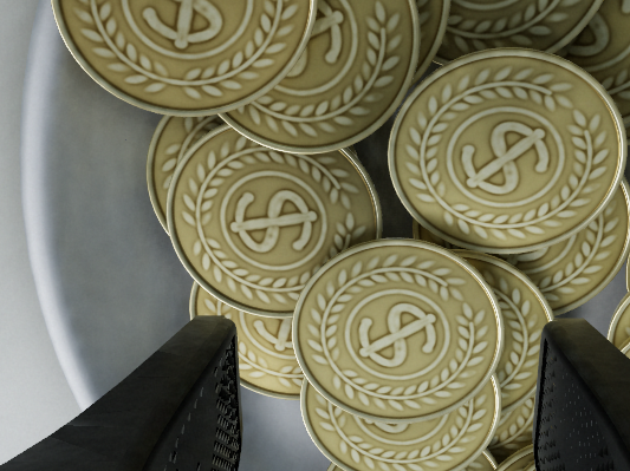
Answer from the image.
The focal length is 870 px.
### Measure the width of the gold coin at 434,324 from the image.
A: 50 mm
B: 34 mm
B

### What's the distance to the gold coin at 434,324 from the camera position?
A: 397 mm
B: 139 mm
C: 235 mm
B

